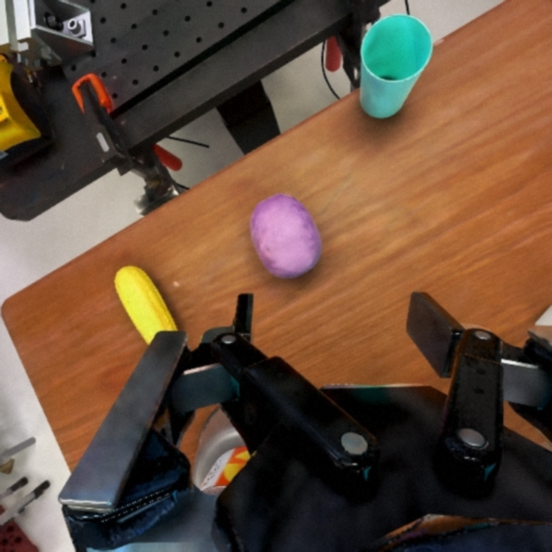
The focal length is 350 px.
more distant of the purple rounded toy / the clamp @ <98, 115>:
The clamp
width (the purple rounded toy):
52 mm
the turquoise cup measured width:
46 mm
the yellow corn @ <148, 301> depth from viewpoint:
310 mm
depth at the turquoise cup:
309 mm
